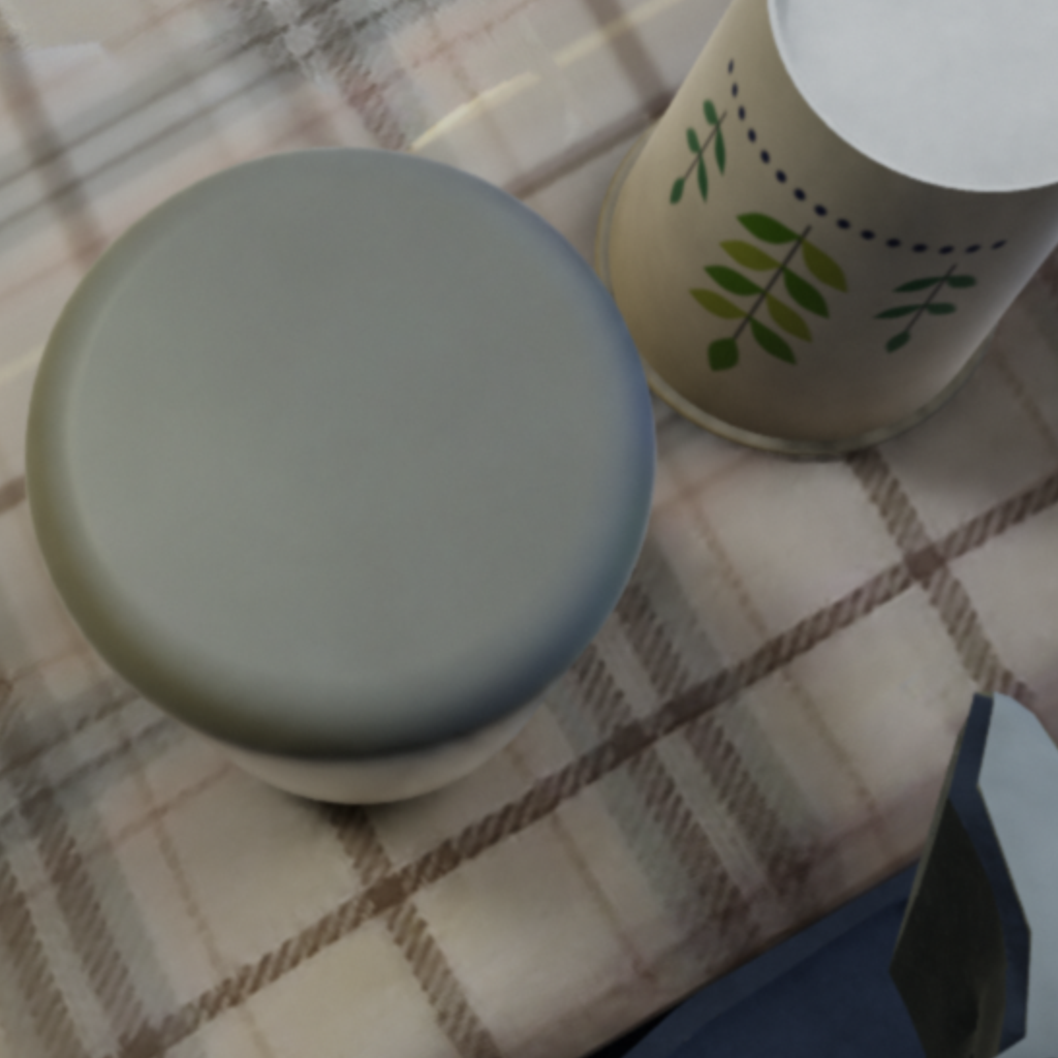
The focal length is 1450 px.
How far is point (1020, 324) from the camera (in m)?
0.26
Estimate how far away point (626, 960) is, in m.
0.24
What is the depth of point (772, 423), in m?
0.25
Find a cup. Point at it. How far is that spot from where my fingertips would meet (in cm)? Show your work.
Where the fingertips would meet: at (341, 670), depth ≈ 13.0 cm
Cup: at (398, 386), depth ≈ 15.2 cm
Forward = object depth - fingertip depth = 15.2 - 13.0 = 2.2 cm
Right of the fingertips ≈ 0.6 cm
Down from the fingertips ≈ -2.8 cm
Straight-line distance = √(forward² + right² + down²) = √(2.2² + 0.6² + (-2.8)²) = 3.6 cm
